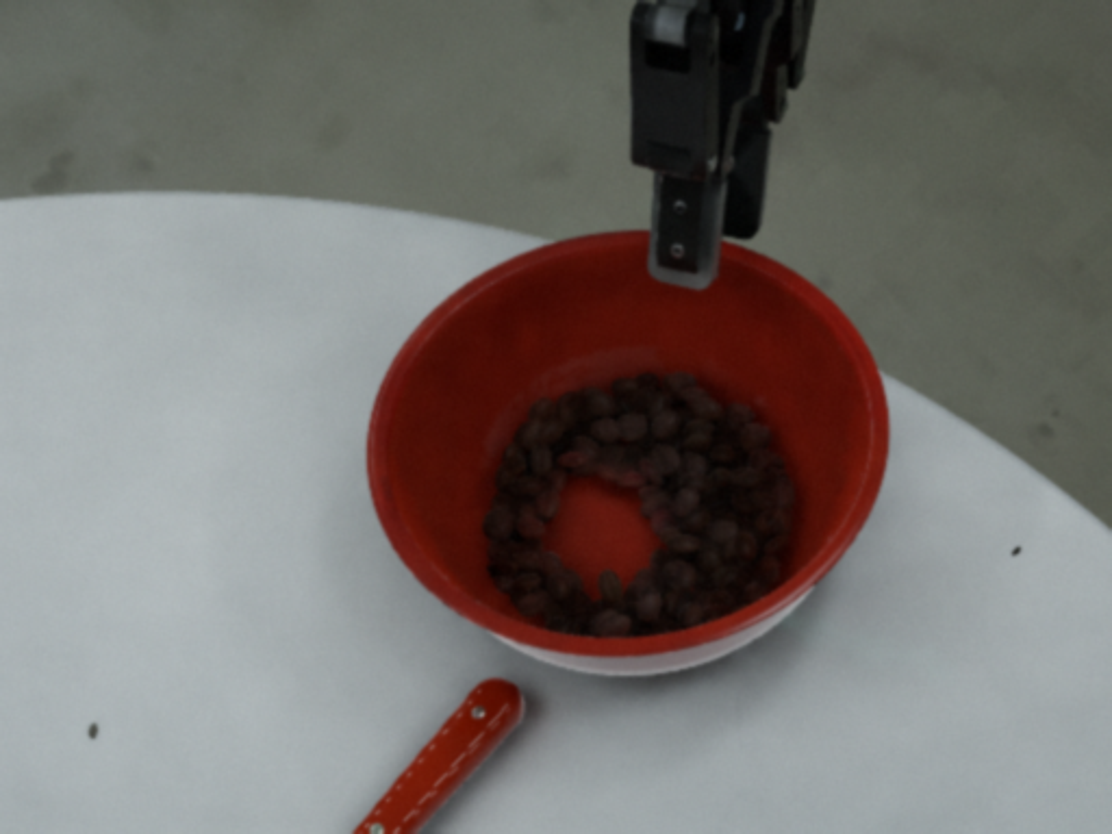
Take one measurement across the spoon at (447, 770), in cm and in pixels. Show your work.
Actual size: about 1.7 cm
Endpoints: (422, 749), (462, 783)
Apparent size = sqrt((462 - 422)^2 + (783 - 749)^2) = 52 px
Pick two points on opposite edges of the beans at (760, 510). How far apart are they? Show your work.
Actual size: about 2.3 cm
Endpoints: (723, 515), (792, 506)
Apparent size = sqrt((792 - 723)^2 + (515 - 506)^2) = 70 px
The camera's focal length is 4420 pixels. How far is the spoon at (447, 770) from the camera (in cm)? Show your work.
Distance = focal length * actual size / apparent size = 4420 * 1.7 / 52 = 144.5 cm
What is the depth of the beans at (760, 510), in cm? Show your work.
Distance = focal length * actual size / apparent size = 4420 * 2.3 / 70 = 145.2 cm
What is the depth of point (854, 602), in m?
1.398
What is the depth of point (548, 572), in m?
1.403
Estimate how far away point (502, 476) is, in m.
1.425
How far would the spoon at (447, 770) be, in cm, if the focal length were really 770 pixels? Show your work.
Distance = focal length * actual size / apparent size = 770 * 1.7 / 52 = 25.2 cm
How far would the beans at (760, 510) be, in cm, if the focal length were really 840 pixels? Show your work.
Distance = focal length * actual size / apparent size = 840 * 2.3 / 70 = 27.6 cm
